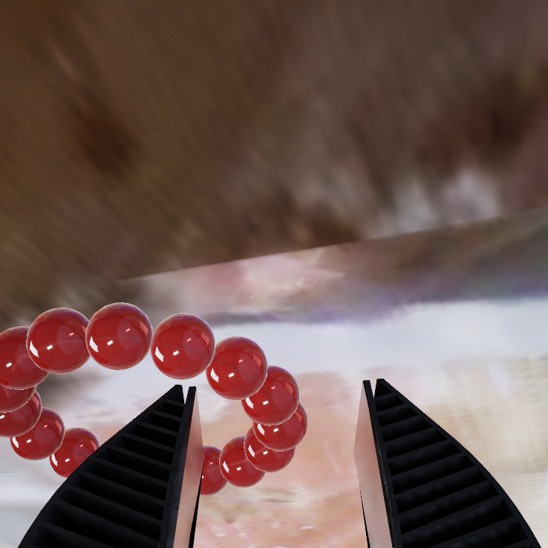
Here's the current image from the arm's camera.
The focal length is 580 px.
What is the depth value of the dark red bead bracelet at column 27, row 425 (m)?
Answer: Roughly 0.135 meters.
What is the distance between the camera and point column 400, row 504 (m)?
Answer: Maybe 0.103 meters.
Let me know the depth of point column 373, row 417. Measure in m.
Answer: About 0.116 meters.
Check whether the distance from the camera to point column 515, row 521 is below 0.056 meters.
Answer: nope
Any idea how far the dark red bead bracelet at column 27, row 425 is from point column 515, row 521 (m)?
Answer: I get 0.105 meters.
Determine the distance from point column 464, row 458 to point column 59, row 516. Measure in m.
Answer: Straight line: 0.075 meters.
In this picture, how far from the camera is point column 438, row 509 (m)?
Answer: The camera is 0.102 meters from point column 438, row 509.
